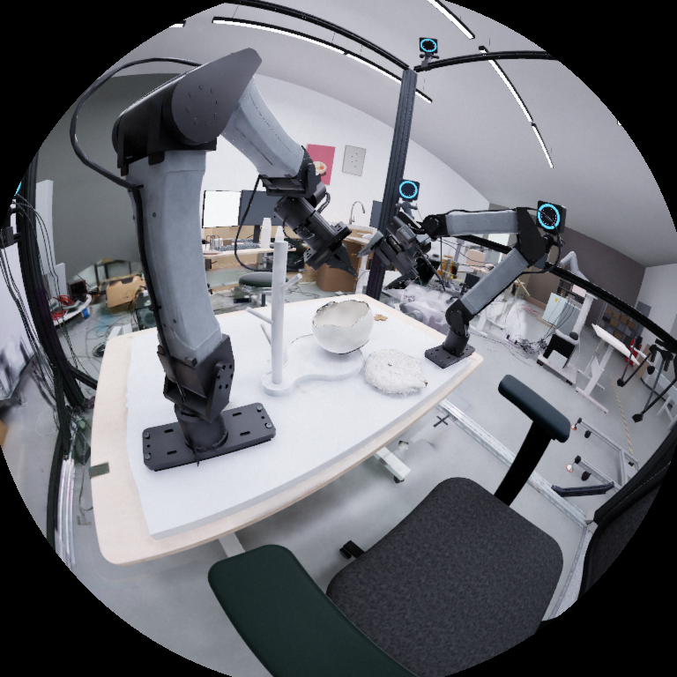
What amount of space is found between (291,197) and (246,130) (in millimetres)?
181

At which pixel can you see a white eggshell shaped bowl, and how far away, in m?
[342,336], 0.469 m

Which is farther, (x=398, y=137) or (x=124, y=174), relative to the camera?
(x=398, y=137)

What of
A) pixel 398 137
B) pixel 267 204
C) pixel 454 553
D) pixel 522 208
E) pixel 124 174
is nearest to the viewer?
pixel 124 174

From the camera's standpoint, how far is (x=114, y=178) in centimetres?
9.8

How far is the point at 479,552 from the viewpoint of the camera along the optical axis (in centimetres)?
30.9

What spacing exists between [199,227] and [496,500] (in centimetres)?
76.4

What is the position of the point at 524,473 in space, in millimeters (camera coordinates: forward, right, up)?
(404, 450, -326)

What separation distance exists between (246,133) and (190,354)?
9.52 inches

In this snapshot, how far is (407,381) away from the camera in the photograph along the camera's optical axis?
46.1 centimetres

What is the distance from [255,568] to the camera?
0.427 feet

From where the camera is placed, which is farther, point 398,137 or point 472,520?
point 398,137

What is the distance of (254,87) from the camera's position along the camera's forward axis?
139 millimetres

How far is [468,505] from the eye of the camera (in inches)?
16.49

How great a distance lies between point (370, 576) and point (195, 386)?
0.430m

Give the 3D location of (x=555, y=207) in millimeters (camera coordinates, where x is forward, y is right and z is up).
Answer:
(619, 899, 542)

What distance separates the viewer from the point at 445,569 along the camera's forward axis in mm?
287

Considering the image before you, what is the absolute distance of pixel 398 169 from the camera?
131.4 cm

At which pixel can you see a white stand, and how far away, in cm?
[310,355], 51.8 cm
